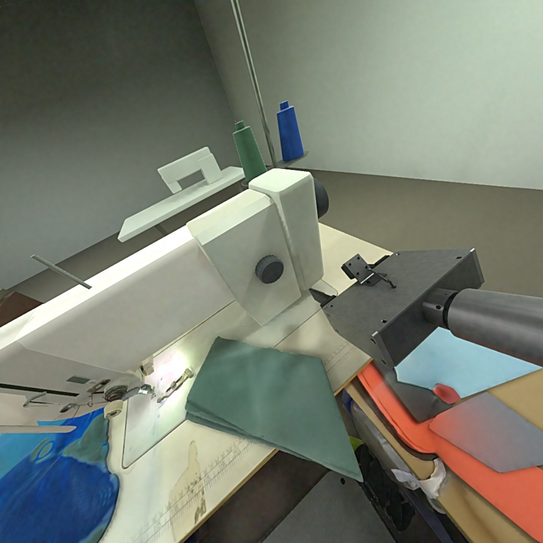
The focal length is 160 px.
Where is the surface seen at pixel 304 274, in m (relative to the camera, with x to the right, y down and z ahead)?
(0.067, 0.006, 0.333)

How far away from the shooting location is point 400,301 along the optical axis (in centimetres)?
16.0

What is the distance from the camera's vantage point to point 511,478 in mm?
288

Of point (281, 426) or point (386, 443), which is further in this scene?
point (386, 443)

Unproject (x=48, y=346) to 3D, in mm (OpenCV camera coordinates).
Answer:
(-246, 82, 180)

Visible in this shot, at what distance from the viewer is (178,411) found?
314 millimetres

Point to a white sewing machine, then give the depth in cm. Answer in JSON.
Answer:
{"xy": [161, 296], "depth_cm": 21.8}

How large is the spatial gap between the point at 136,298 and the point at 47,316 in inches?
3.38

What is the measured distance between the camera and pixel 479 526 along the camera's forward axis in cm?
27.3

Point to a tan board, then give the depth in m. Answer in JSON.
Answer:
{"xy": [467, 517], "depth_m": 0.281}

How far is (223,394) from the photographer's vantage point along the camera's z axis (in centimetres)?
29.9

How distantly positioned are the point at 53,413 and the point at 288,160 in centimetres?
69.5

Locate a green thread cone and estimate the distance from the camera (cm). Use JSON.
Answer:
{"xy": [244, 142], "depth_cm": 41.1}

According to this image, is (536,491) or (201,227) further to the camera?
(536,491)

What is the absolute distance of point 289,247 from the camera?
286mm

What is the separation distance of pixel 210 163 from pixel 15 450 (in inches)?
66.97

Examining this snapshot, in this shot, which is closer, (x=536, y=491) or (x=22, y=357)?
(x=22, y=357)

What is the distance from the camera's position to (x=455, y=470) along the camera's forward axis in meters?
0.31

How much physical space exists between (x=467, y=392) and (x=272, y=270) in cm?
52.2

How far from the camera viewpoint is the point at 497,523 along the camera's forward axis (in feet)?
0.89
